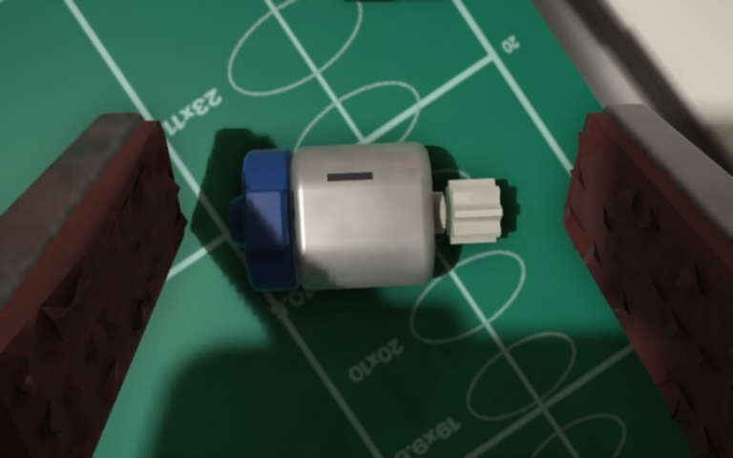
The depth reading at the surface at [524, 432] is 8.9 centimetres.
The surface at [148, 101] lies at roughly 8.9 centimetres from the camera.
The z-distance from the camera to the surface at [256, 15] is 8.9 centimetres.
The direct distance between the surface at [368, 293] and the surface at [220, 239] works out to 2.5 centimetres.
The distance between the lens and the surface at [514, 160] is 8.9 centimetres.
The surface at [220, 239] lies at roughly 8.9 centimetres from the camera.
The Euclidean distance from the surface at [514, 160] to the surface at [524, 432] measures 4.3 centimetres.
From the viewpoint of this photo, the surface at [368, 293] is 8.9 centimetres away.
